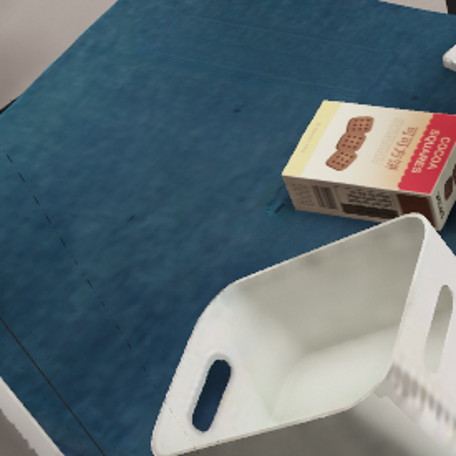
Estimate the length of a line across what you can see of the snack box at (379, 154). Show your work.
True size ~ 11.0 cm
Opposite edges: (371, 220), (386, 108)
Apparent size = sqrt((386 - 371)**2 + (220 - 108)**2) = 113 px
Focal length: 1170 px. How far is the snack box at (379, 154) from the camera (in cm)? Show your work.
Depth = focal length * true size / apparent size = 1170 * 11.0 / 113 = 113.9 cm
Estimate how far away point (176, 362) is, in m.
1.01
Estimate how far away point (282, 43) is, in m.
1.27
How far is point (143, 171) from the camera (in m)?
1.19
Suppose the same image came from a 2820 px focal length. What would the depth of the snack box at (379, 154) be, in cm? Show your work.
Depth = focal length * true size / apparent size = 2820 * 11.0 / 113 = 274.5 cm
